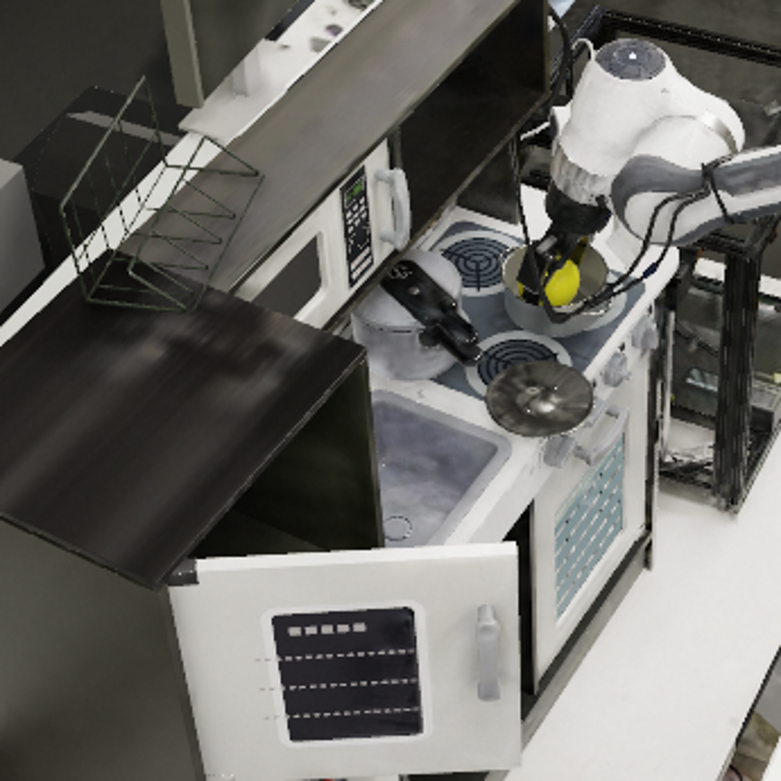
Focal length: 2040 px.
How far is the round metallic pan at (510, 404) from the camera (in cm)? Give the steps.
Real span ≈ 12.0 cm
Edges: (484, 399), (595, 399)
Apparent span = 595 − 484 = 111 px
Distance = focal length × real span ÷ apparent span = 2040 × 12.0 ÷ 111 = 220.5 cm
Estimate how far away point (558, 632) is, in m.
2.471
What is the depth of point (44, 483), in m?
1.647
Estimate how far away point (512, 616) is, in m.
1.623
